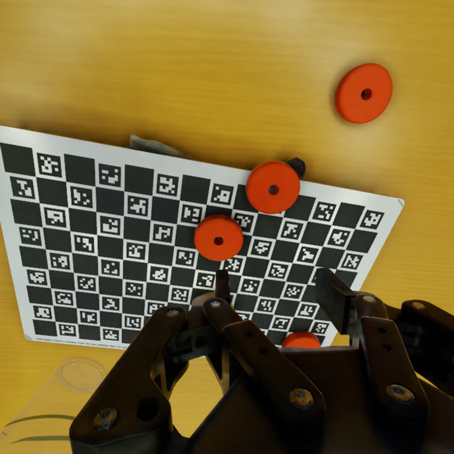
Question: Give the horizontal offset in the image from the fingertips to the orange disc at (364, 73). No need to be exact.
Answer: right by 7 cm

Question: What three-part shift, in the hand's frame, reaches the point at (310, 321)? No need to be exact.
Answer: right by 6 cm, down by 8 cm, forward by 7 cm

Question: Where do I need to move, side to side and up and down, to be pointing at the point at (303, 323)? No need to be exact.
Answer: right by 5 cm, down by 8 cm

Question: how much do we translate the arm in the plane normal to the approach direction to target the point at (128, 287)
No need to be exact.
Answer: left by 11 cm, down by 3 cm

Question: Given the gripper's current pointing direction, how far ahead of the fingertips is the orange disc at (364, 73)? No need to be exact.
Answer: 4 cm

